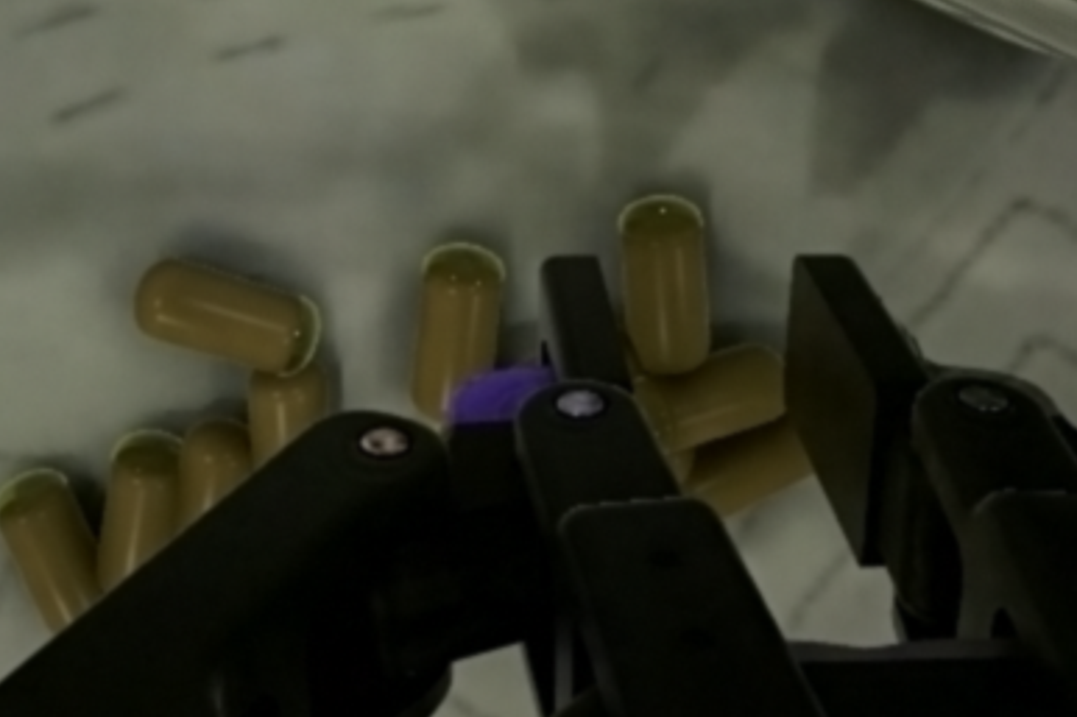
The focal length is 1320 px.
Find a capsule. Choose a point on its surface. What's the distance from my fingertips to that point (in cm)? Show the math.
Where the fingertips would meet: at (687, 329), depth ≈ 17.0 cm
Capsule: at (654, 238), depth ≈ 19.1 cm
Forward = object depth − fingertip depth = 19.1 − 17.0 = 2.1 cm
Right of the fingertips ≈ -0.1 cm
Down from the fingertips ≈ -1.1 cm
Distance = √(forward² + right² + down²) = √(2.1² + (-0.1)² + (-1.1)²) = 2.4 cm
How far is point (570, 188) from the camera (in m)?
0.201
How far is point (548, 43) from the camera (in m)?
0.192
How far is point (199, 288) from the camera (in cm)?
19.0
